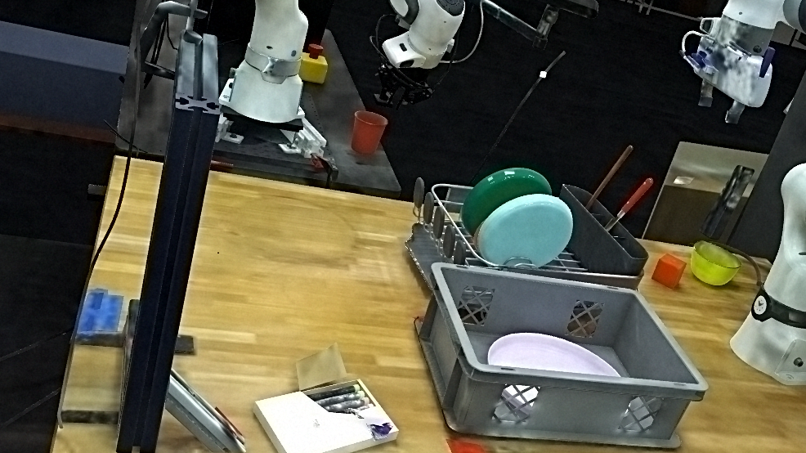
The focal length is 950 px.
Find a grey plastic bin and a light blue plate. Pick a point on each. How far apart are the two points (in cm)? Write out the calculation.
Grey plastic bin: pixel (472, 394), depth ≈ 134.5 cm
Light blue plate: pixel (537, 236), depth ≈ 175.0 cm
Difference in the image plane ≈ 22.0 cm
Depth difference = 175.0 - 134.5 = 40.5 cm
Distance = sqrt(difference in the image plane^2 + depth difference^2) = sqrt(22.0^2 + 40.5^2) = 46.1 cm
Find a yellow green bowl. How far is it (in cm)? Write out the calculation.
Location: (715, 268)
Edges: (691, 254), (734, 275)
Apparent size = sqrt((734 - 691)^2 + (275 - 254)^2) = 48 px
Physical size ≈ 10.5 cm
Depth = focal length * physical size / apparent size = 950 * 10.5 / 48 = 207.8 cm
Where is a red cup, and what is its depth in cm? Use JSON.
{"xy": [363, 144], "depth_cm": 219.5}
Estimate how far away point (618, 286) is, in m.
1.75
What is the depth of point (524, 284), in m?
1.61
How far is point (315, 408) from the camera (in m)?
1.28
